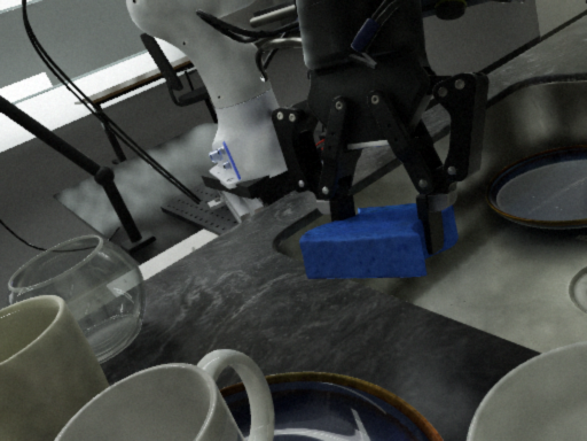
Between pixel (337, 246) and pixel (558, 236), the nearer to the camera turns out to be pixel (337, 246).
The depth of the blue sponge @ (323, 248) is 312 millimetres.
The estimated depth of pixel (391, 203) from the camera is 738 millimetres.
